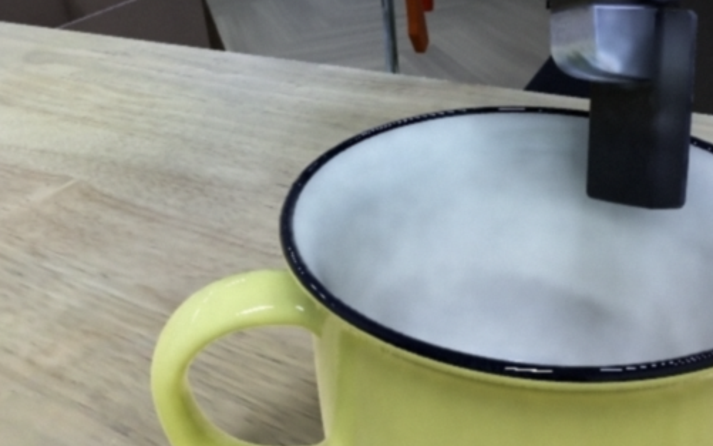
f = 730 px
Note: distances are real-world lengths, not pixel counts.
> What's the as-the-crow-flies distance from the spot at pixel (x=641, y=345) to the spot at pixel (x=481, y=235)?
Estimated: 46 millimeters.
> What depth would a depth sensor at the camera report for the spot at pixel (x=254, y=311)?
About 139 millimeters.
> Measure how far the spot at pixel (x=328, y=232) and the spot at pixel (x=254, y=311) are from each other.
Best guess: 28 millimeters.
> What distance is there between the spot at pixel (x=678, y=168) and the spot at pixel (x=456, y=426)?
I get 63 millimeters.
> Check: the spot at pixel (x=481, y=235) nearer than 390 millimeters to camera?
yes
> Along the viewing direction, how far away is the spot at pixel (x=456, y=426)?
Roughly 120 millimeters.
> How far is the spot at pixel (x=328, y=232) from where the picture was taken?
I'd say 159 millimeters.
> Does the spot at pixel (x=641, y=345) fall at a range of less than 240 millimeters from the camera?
yes
